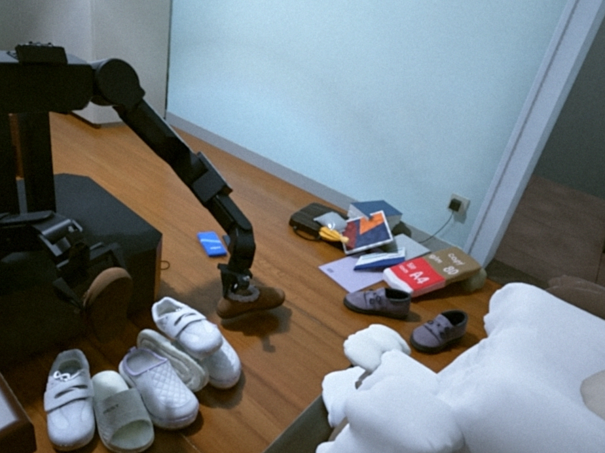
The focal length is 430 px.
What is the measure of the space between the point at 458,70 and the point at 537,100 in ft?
1.139

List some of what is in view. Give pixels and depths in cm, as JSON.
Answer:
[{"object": "notebook", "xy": [373, 232], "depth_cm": 196.4}, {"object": "cream slide", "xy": [117, 406], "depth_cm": 102.3}, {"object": "white clog", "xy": [167, 390], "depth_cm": 107.9}, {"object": "buckled shoe", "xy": [400, 306], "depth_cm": 159.1}, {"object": "white sneaker", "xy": [190, 333], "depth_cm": 113.3}, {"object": "tan shoe", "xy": [113, 299], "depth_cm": 88.0}]

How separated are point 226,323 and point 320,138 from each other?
1.281 meters

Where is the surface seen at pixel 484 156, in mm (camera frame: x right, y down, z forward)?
(798, -307, 1877)

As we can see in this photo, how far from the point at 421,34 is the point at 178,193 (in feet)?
4.512

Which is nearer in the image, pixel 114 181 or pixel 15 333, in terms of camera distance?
pixel 15 333

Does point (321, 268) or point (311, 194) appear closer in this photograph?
point (321, 268)

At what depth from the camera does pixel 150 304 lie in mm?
1449

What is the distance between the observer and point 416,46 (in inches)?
75.67

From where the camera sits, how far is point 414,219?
85.17 inches

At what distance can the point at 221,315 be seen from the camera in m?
1.390

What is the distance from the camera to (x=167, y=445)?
1.040m

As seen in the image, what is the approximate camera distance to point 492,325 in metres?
0.582

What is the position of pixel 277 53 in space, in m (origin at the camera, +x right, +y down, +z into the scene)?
(-0.140, -0.965, 2.389)

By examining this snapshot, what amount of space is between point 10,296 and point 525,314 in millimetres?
1091

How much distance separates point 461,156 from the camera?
1.937m

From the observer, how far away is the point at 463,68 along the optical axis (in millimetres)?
1828

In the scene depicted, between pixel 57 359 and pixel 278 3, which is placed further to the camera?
pixel 278 3
